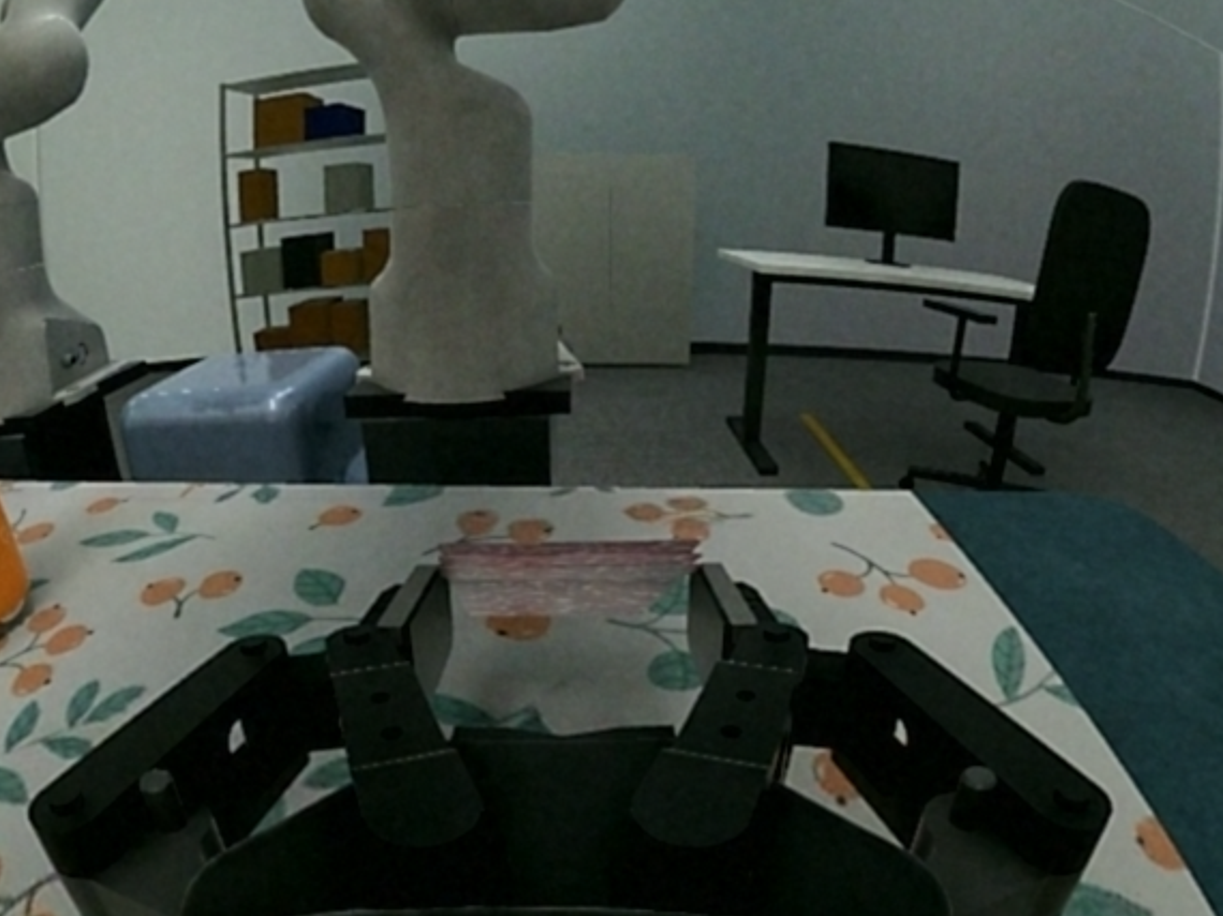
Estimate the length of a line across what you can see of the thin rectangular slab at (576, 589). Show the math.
Actual size ≈ 5.7 cm
Endpoints: (457, 592), (671, 588)
Size in pixels = sqrt((671 - 457)^2 + (592 - 588)^2) = 214 px
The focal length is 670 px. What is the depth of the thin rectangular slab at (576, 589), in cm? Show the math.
Depth = focal length * actual size / size in pixels = 670 * 5.7 / 214 = 17.8 cm
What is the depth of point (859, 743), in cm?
10.7
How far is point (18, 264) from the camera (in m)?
0.444
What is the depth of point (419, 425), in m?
0.474
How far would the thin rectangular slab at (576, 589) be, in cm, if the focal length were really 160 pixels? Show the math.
Depth = focal length * actual size / size in pixels = 160 * 5.7 / 214 = 4.3 cm
